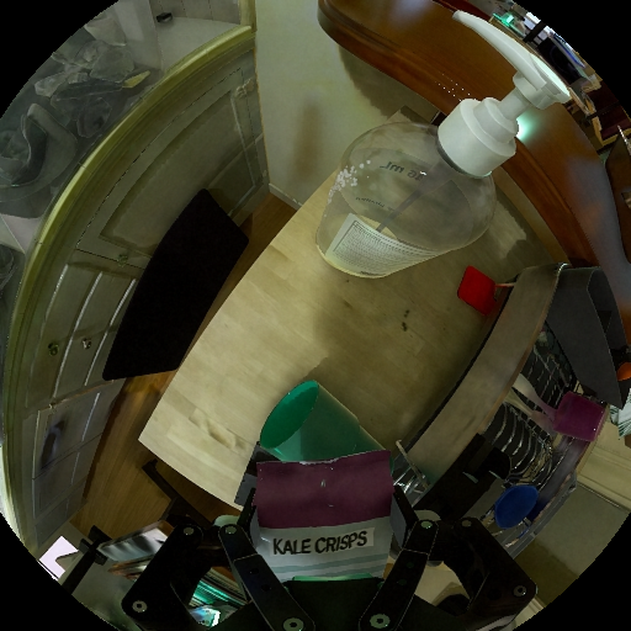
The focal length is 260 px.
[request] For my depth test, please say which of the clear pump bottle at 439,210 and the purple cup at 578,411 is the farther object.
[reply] The purple cup.
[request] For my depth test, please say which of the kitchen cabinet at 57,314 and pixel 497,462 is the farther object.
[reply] The kitchen cabinet at 57,314.
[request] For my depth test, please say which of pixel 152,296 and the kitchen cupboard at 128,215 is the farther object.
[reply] Pixel 152,296.
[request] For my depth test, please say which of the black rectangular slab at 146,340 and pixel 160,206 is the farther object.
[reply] The black rectangular slab at 146,340.
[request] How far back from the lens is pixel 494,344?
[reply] 22.9 centimeters.
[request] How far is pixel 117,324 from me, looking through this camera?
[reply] 68.7 centimeters.
